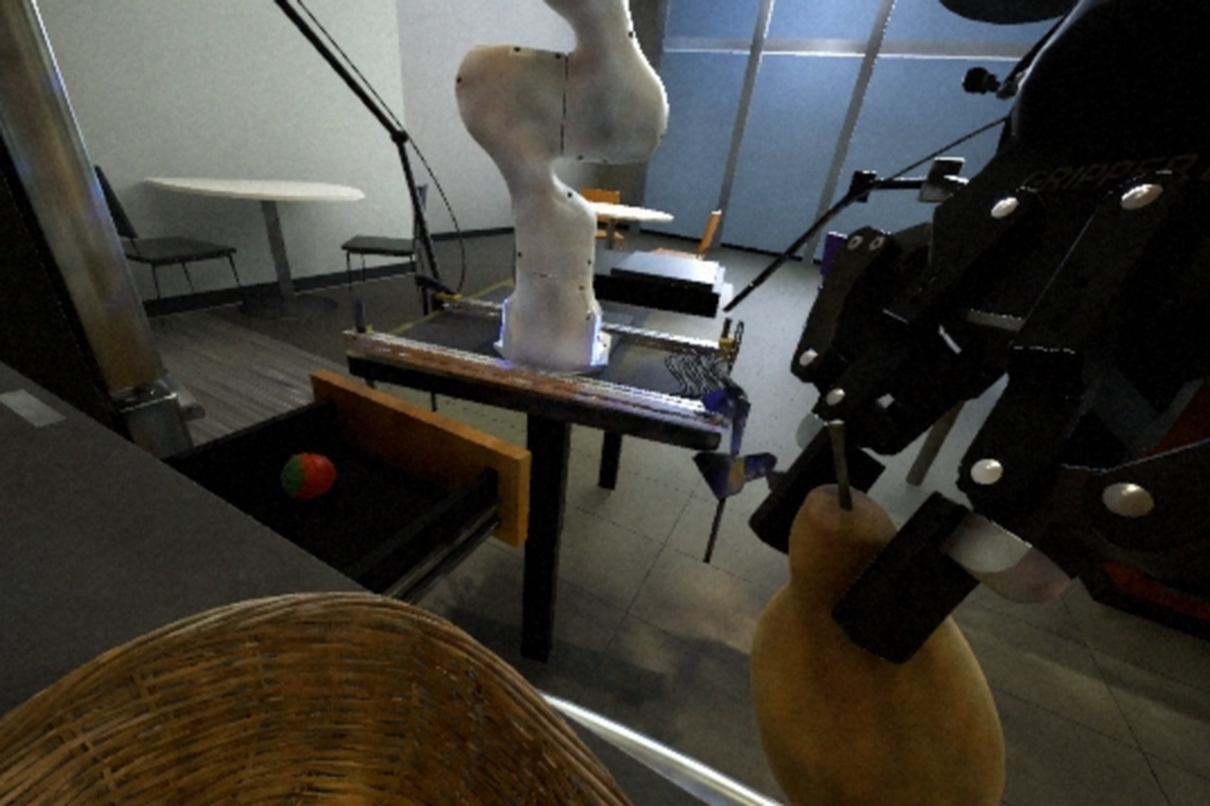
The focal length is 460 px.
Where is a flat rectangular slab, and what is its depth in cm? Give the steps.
Pixel: (636, 266)
Endpoints: (620, 262), (716, 277)
Span in pixels = sqrt((716 - 620)**2 + (277 - 262)**2) = 97 px
Actual span ~ 23.7 cm
Distance = focal length * actual span / span in pixels = 460 * 23.7 / 97 = 112.4 cm
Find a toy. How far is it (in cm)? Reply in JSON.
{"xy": [300, 485], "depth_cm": 44.1}
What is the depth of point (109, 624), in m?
0.209
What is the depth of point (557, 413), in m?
0.642
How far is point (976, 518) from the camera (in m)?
0.090
